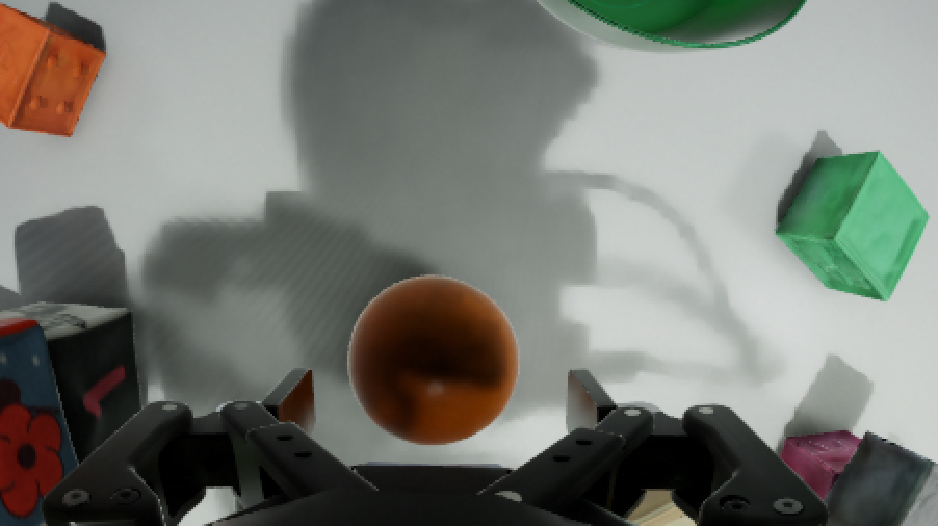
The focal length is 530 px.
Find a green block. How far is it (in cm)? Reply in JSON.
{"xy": [847, 238], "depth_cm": 19.8}
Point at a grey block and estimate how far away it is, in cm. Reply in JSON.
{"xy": [884, 520], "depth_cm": 15.4}
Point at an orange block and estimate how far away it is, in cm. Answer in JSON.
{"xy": [44, 69], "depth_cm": 20.7}
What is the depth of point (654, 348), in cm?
25.1
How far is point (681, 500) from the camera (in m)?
0.11
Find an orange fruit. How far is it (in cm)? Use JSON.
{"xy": [414, 391], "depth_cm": 18.0}
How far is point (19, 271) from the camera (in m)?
0.25
